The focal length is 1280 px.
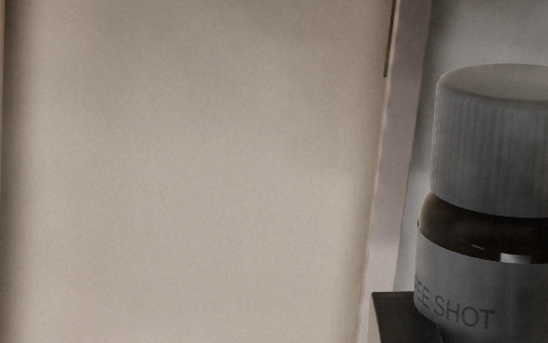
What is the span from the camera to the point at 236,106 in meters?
0.277

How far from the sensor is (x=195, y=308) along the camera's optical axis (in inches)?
11.44

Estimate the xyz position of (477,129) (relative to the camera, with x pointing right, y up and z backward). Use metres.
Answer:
(0.023, 0.005, -0.146)

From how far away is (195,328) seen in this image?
0.292m

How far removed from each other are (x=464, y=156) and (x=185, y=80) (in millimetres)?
134

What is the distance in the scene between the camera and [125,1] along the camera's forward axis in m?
0.269

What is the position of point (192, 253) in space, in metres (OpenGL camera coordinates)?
(-0.018, -0.018, -0.286)

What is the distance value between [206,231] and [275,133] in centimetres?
2.7

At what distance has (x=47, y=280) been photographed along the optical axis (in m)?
0.287

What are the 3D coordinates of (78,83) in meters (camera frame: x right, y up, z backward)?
(-0.042, 0.019, -0.274)

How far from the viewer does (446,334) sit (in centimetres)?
15.4

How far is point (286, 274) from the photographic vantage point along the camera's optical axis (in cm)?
28.9

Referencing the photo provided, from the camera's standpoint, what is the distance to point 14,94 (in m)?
0.275

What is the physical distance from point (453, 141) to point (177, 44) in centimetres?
13.2

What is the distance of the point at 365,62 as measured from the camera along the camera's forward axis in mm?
274
